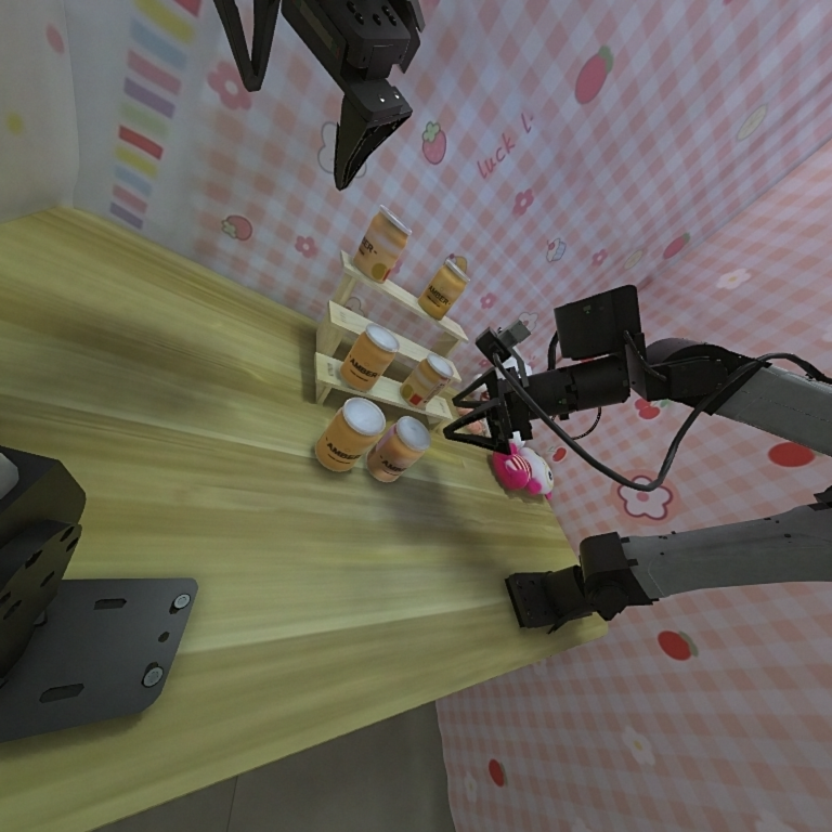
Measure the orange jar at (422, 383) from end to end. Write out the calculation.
Real size: about 11.0 cm
Edges: (406, 401), (445, 360)
Size in the image = sqrt((445 - 406)^2 + (401 - 360)^2) = 57 px
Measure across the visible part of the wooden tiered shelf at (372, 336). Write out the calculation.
Real size: about 28.4 cm
Edges: (320, 324), (449, 355)
Size in the image = sqrt((449 - 320)^2 + (355 - 324)^2) = 133 px
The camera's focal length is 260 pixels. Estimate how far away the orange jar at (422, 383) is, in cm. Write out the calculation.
Depth = focal length * real size / size in the image = 260 * 11.0 / 57 = 50.2 cm
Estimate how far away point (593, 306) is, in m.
0.259
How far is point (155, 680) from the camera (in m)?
0.159
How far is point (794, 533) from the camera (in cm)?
26.9
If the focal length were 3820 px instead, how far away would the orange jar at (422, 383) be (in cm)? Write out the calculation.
Depth = focal length * real size / size in the image = 3820 * 11.0 / 57 = 737.2 cm
